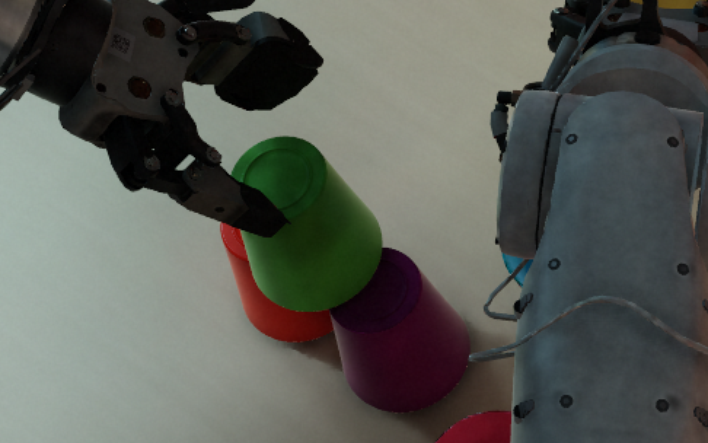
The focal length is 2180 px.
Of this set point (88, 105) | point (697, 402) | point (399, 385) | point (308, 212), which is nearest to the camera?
point (697, 402)

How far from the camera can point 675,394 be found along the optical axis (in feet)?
2.854

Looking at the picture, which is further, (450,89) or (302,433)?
(450,89)

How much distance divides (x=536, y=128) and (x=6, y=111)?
54.6cm

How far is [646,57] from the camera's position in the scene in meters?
1.014

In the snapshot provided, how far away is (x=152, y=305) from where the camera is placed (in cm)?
130.7

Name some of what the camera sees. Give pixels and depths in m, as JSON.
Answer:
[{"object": "purple plastic cup", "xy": [421, 362], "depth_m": 1.199}]

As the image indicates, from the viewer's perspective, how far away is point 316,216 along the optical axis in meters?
1.126

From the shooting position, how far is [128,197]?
1.349m

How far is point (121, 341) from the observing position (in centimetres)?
130.0

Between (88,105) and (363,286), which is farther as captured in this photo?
(363,286)

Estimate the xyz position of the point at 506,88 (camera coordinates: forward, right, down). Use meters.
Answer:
(1.321, 0.092, -0.081)

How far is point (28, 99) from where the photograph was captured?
1405 millimetres

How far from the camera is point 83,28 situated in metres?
1.033

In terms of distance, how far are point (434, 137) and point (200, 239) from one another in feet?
0.508

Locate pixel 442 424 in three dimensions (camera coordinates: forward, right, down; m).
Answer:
(1.224, 0.049, 0.114)

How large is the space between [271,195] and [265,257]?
39 millimetres

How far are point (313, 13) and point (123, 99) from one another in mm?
363
